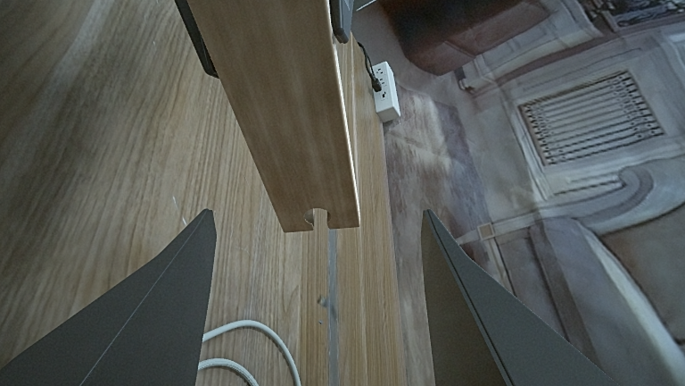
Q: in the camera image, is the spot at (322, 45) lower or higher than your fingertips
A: Higher.
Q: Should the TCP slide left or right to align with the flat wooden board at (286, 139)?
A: Left.
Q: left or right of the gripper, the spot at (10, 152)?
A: Left.
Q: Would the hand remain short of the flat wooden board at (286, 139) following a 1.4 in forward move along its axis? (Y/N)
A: N.
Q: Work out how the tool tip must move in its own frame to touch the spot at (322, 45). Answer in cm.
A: Right: 0.2 cm, up: 5.8 cm, forward: 0.8 cm.
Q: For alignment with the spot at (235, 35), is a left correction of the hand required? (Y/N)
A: Y.
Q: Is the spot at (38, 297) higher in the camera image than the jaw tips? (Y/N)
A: N.
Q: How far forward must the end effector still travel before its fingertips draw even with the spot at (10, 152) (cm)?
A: Roughly 7.2 cm.
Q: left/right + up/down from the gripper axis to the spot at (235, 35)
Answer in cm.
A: Left: 2.3 cm, up: 6.1 cm.
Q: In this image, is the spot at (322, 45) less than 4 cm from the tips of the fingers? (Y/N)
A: N.
